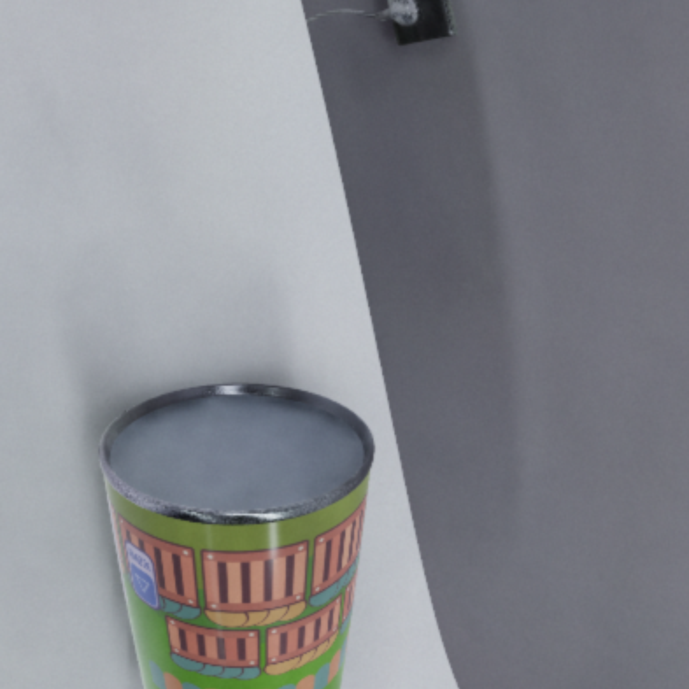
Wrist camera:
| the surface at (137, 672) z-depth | 181 mm |
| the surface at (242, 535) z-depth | 105 mm |
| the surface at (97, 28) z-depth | 118 mm |
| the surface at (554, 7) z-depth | 396 mm |
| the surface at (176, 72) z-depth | 133 mm |
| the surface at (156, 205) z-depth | 141 mm |
